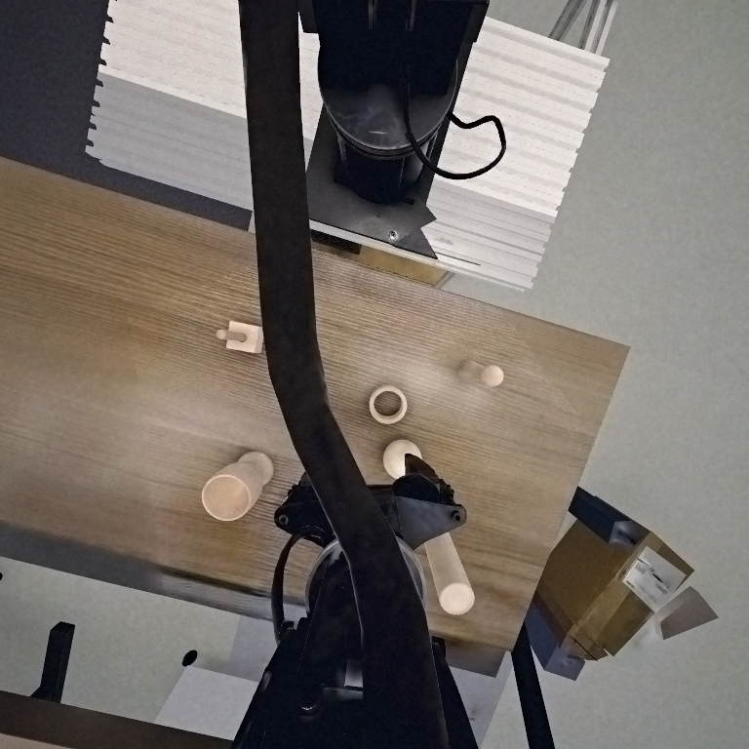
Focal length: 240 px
6 centimeters of clearance, enough for the wooden egg cup?
Answer:
Yes.
Work out how far the wooden ring is from the camera's viewpoint. (Unit: centimetres)
Answer:
Depth: 25.7 centimeters.
Estimate the camera's range to the wooden egg cup. (Unit: centimetres)
Answer:
The wooden egg cup sits about 22.1 centimeters away.
Determine the physical width of the wooden ring. (Unit: centimetres)
Answer:
4.0 centimeters, roughly.
The tall wooden cylinder is how far from the camera, in centimetres?
Answer:
About 19.6 centimeters.
Length of the straight line joining the tall wooden cylinder seen at [461, 591] and the wooden egg cup seen at [239, 477], in centimetres?
Answer:
Around 21.5 centimeters.
